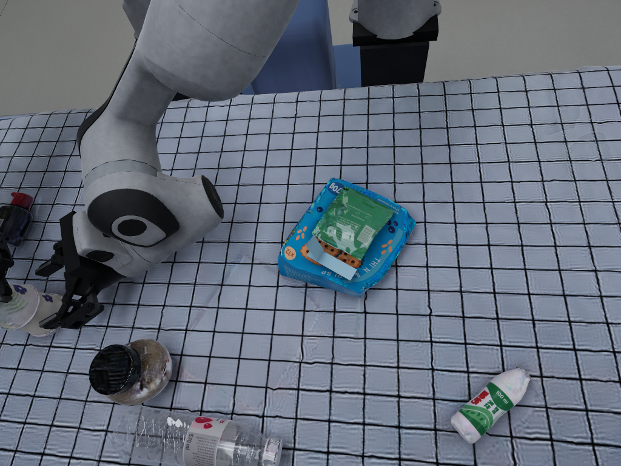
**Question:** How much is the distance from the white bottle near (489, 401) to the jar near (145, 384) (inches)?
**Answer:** 17.8 inches.

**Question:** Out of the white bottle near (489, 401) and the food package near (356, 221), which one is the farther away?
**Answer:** The food package.

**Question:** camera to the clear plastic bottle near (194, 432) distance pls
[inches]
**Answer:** 19.1 inches.

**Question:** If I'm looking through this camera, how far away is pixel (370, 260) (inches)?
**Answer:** 22.7 inches.

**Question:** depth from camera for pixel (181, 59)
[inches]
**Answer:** 12.7 inches.

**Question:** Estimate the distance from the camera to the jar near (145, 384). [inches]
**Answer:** 20.2 inches.

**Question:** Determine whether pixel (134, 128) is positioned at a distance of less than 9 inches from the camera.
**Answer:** No.

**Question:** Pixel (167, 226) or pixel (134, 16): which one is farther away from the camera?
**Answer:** Pixel (134, 16).

